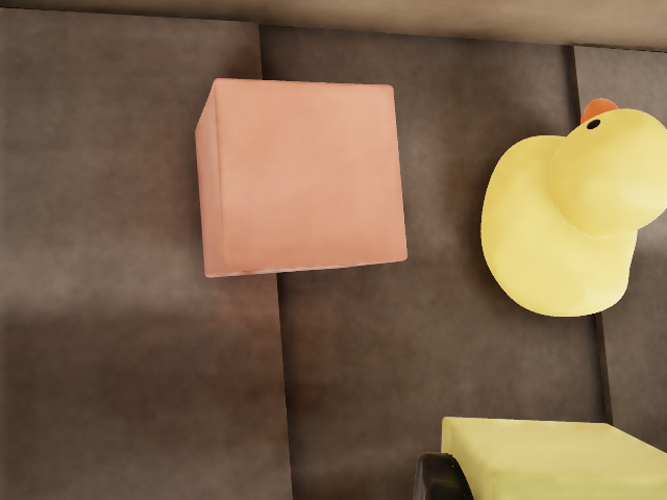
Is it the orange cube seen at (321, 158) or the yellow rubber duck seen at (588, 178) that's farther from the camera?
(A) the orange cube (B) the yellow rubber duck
B
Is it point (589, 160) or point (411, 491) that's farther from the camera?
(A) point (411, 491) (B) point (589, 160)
A
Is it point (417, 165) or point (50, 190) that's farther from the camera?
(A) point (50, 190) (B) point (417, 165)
B
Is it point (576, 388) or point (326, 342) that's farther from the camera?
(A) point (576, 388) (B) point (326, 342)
A
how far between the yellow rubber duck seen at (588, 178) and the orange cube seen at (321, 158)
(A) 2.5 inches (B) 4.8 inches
A
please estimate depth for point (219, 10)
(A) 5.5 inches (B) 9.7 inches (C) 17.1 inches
A
